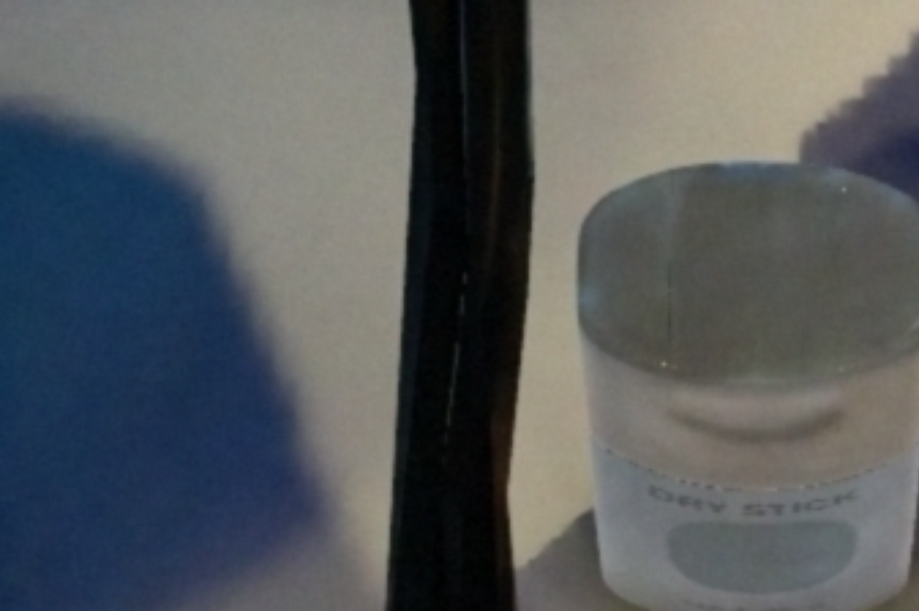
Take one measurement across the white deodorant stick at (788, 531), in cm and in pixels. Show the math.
Real size ~ 4.4 cm
Endpoints: (597, 530), (913, 532)
Apparent size = sqrt((913 - 597)**2 + (532 - 530)**2) = 316 px
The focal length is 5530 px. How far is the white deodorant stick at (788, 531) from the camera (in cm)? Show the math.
Distance from the camera = focal length * real size / apparent size = 5530 * 4.4 / 316 = 77.0 cm
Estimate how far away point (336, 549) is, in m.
0.80
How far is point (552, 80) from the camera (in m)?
0.82
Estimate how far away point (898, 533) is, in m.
0.76
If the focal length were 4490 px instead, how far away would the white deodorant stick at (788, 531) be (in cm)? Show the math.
Distance from the camera = focal length * real size / apparent size = 4490 * 4.4 / 316 = 62.5 cm
